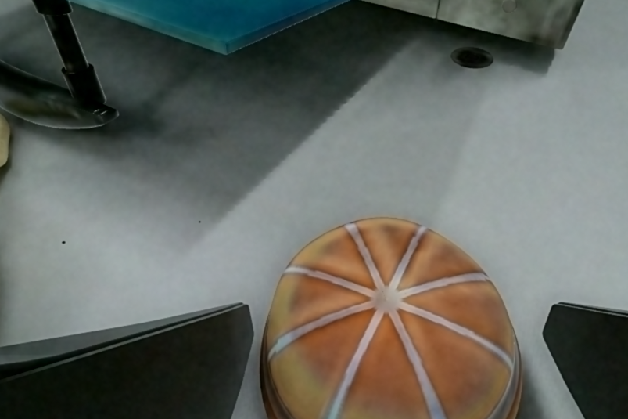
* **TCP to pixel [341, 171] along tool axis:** 7 cm
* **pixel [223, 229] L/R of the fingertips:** left
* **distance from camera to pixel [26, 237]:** 14 cm
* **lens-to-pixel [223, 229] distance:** 14 cm
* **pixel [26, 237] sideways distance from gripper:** left by 12 cm
